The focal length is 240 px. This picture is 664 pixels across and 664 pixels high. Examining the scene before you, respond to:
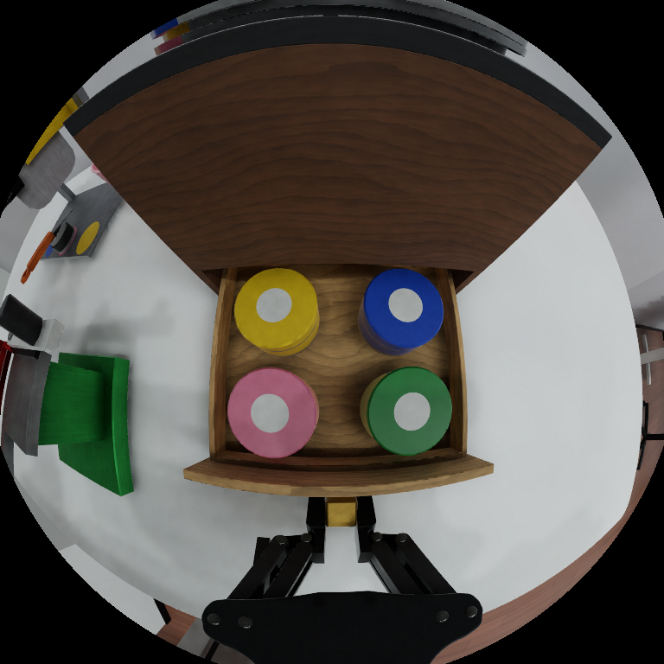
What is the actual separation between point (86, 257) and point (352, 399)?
0.300m

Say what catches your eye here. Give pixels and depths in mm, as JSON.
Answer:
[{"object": "yellow tin", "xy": [290, 315], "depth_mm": 102}, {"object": "pink tin", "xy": [271, 414], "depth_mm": 91}, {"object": "green tin", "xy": [405, 393], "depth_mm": 93}, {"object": "blue tin", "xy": [384, 324], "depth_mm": 101}]

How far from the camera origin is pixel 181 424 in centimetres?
12.5

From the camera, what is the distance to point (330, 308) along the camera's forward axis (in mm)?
131

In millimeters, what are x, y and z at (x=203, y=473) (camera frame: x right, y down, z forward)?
(-53, 59, 79)

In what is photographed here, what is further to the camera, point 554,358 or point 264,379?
point 554,358

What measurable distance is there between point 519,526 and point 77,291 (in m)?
0.460

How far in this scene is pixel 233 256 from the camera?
9.1cm

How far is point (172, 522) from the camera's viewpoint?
0.106m

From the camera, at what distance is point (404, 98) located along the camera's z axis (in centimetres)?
3.1

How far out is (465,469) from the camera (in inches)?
3.21

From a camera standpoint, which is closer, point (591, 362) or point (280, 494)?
point (280, 494)

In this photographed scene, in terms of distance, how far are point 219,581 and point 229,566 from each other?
0.95 inches

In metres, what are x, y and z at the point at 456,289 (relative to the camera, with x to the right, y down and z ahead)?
(0.070, -0.024, 0.121)

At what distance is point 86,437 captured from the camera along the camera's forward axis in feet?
0.280

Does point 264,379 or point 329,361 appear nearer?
point 264,379

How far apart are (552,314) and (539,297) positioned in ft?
0.069

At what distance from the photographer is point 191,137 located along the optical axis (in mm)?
36
